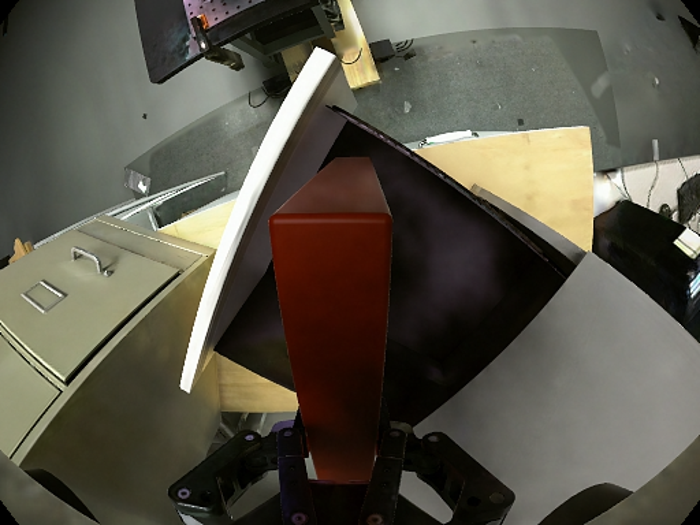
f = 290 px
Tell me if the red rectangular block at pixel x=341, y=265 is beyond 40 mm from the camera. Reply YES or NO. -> YES
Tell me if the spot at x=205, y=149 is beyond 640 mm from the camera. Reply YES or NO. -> YES
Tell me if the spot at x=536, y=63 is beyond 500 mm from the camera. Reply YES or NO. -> YES
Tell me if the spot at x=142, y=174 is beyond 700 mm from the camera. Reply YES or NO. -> YES
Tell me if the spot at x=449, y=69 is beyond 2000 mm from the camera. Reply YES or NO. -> NO
